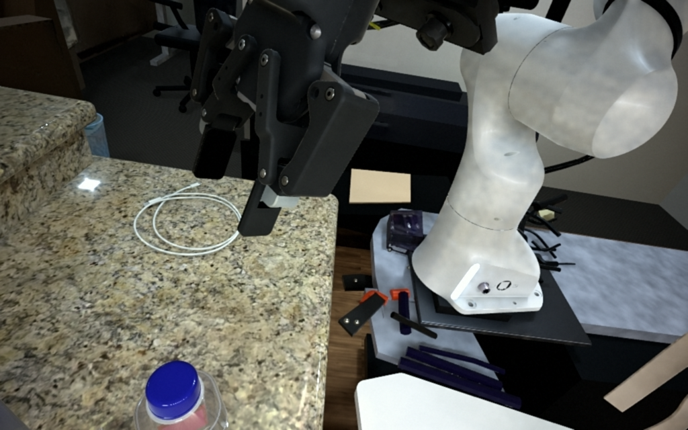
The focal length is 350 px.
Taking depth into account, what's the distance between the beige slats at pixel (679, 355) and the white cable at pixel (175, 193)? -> roughly 69.9 cm
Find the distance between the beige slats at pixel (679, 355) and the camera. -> 29.4 cm or so.
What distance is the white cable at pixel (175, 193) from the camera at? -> 64.1 cm from the camera.
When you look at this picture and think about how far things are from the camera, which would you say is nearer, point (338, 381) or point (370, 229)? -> Point (338, 381) is the nearer one.
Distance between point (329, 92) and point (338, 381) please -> Looks like 128.7 cm.
